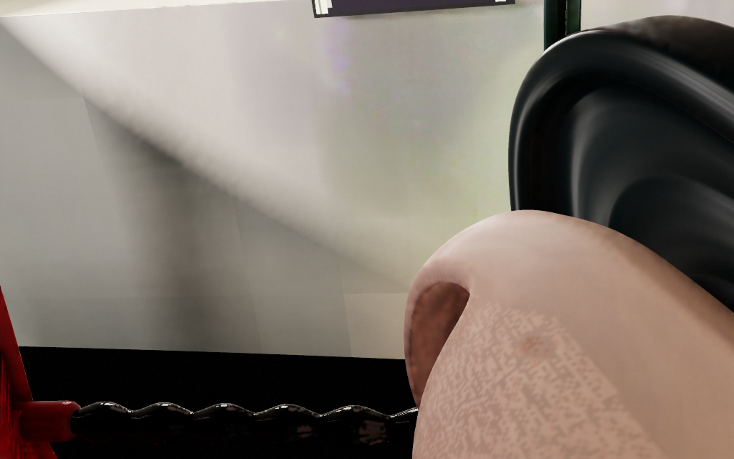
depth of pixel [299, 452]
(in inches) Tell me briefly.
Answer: About 63.5 inches from the camera.
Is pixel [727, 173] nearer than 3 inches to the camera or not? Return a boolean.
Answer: false
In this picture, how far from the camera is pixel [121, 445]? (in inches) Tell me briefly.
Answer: It's about 66.3 inches away.
